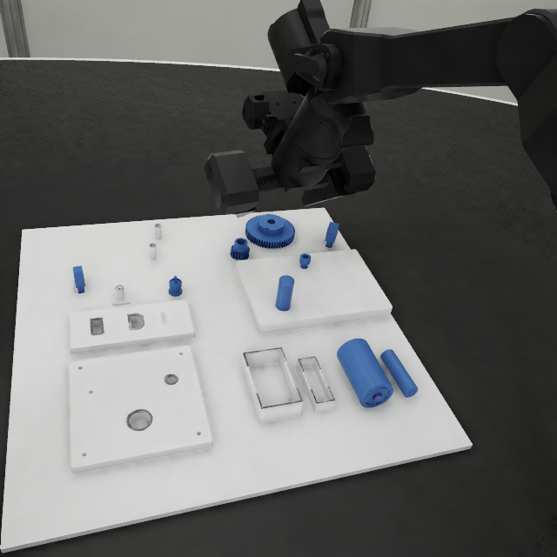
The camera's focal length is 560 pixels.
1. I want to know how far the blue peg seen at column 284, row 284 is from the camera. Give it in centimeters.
56.4 cm
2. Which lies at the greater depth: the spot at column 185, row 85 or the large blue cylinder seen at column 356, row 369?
the spot at column 185, row 85
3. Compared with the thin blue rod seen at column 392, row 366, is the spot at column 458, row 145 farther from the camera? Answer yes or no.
yes
